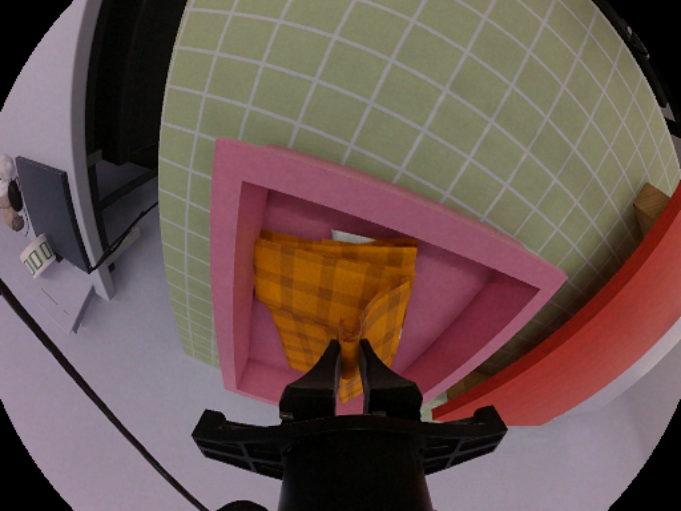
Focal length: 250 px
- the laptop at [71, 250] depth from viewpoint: 31.6 cm.
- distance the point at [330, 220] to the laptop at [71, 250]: 56.2 cm.
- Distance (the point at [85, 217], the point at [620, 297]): 79.2 cm.
